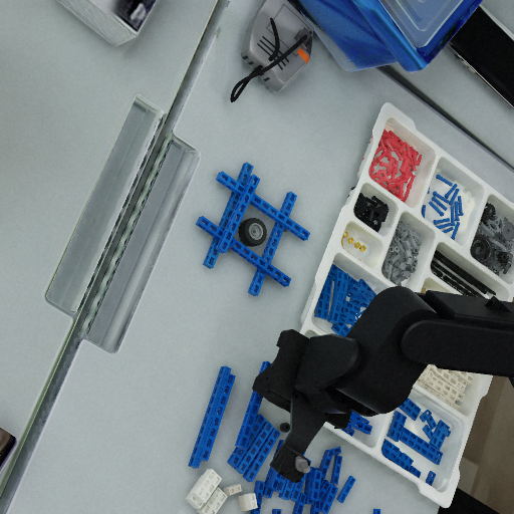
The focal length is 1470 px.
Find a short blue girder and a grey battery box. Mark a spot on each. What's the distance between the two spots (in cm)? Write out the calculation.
Short blue girder: at (326, 504), depth ~ 158.9 cm
Grey battery box: at (256, 34), depth ~ 160.4 cm
Difference across the image ~ 51.6 cm
Depth difference = 160.4 - 158.9 = 1.5 cm
Straight-line distance = sqrt(difference across the image**2 + depth difference**2) = sqrt(51.6**2 + 1.5**2) = 51.6 cm
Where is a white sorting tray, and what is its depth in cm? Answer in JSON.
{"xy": [451, 170], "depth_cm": 175.0}
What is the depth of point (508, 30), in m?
1.846
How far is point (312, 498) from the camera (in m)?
1.570
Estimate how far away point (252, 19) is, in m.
1.618
